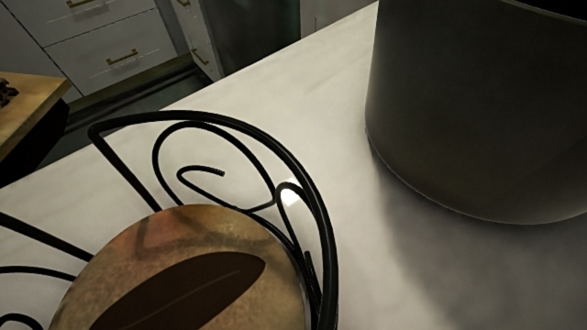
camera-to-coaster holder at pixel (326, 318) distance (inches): 2.3
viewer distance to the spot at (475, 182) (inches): 4.9
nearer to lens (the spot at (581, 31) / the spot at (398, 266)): spot at (581, 31)
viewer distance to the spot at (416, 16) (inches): 3.9
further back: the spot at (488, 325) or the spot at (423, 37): spot at (488, 325)
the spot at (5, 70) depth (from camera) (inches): 46.2
